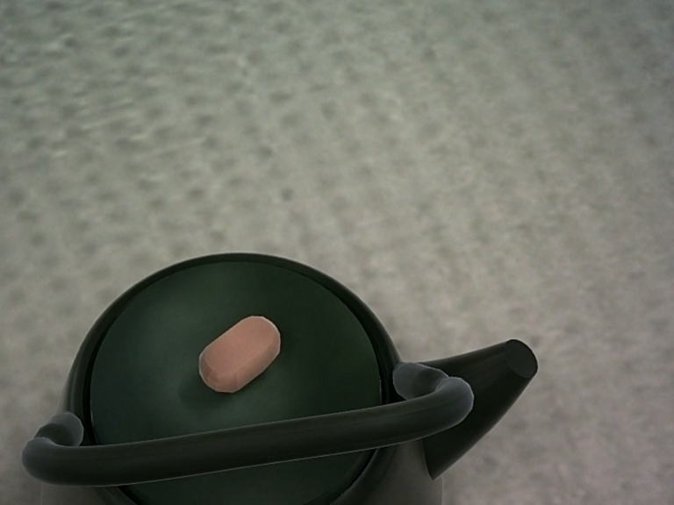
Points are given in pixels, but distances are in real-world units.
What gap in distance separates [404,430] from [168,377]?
0.283ft

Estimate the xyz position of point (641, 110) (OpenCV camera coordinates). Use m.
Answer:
(0.086, -0.040, 0.582)

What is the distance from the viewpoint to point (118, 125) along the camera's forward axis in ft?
1.90

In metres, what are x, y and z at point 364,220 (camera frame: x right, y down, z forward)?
(0.008, -0.009, 0.562)

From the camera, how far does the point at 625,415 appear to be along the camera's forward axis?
1.750ft

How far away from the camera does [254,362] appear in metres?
0.45

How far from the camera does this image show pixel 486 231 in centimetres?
56.1

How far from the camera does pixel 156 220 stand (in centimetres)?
56.2

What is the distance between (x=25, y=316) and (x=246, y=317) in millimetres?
99

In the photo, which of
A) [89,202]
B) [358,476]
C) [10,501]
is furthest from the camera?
[89,202]

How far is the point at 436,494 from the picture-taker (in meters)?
0.50

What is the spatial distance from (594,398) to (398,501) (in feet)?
0.28

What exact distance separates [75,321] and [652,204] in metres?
0.16

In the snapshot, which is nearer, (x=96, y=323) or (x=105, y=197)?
(x=96, y=323)

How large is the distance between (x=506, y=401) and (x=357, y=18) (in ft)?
0.53

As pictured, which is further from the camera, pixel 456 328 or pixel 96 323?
pixel 456 328

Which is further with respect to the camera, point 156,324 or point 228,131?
point 228,131

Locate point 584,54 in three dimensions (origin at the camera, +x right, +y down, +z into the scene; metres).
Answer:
(0.071, -0.057, 0.591)

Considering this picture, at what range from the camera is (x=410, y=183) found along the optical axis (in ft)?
1.87

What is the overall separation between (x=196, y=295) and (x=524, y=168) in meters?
0.13

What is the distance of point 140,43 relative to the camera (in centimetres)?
59.2

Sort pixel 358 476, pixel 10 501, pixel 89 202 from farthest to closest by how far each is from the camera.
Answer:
pixel 89 202 > pixel 10 501 > pixel 358 476

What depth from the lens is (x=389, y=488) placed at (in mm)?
464
